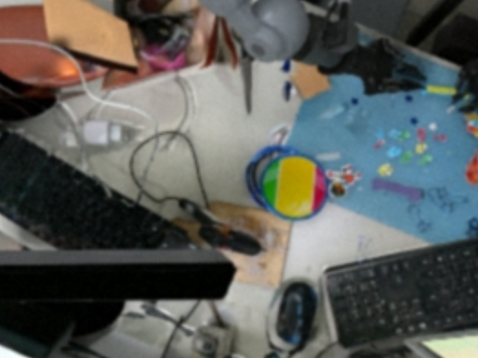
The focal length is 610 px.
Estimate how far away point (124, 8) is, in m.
1.058
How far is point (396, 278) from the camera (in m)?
0.983
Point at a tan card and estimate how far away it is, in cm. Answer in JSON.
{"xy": [101, 44], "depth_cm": 96.7}
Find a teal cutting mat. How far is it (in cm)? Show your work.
Location: (353, 134)
Edges: (415, 236), (436, 95)
Span in pixels = √((436 − 415)² + (236 − 95)²) = 143 px
Physical span ≈ 24.8 cm
Depth = focal length × physical span ÷ span in pixels = 610 × 24.8 ÷ 143 = 105.8 cm
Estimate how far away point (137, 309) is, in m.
0.981
